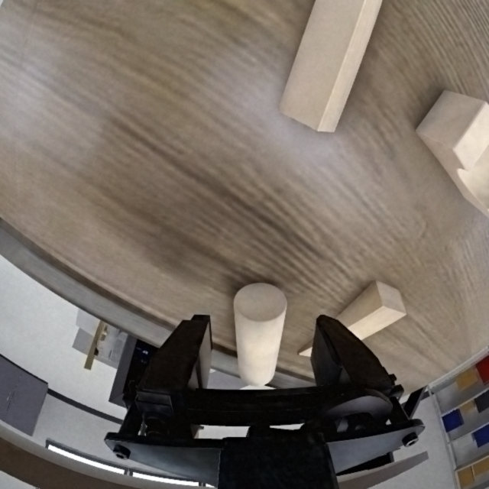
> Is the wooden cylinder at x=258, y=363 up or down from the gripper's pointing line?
down
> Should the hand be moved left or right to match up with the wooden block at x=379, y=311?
right
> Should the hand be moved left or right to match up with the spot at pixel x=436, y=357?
right
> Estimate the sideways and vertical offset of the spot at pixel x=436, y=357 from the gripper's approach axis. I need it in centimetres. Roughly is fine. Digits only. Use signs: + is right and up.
(24, -13)
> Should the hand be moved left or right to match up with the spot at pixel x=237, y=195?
left
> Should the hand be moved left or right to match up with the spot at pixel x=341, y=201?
right
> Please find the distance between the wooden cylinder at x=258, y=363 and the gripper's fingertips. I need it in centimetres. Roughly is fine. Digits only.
5
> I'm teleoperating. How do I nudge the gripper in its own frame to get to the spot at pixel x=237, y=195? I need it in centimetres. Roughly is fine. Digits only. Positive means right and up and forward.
(-1, 7, 2)
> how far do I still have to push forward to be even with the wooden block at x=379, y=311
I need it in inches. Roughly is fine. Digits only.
1
